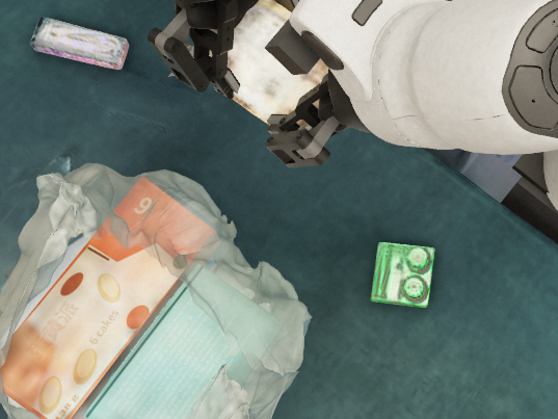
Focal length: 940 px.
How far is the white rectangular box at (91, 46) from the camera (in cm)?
103.8
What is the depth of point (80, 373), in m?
0.89
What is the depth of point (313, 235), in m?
1.06
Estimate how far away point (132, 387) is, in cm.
86.7
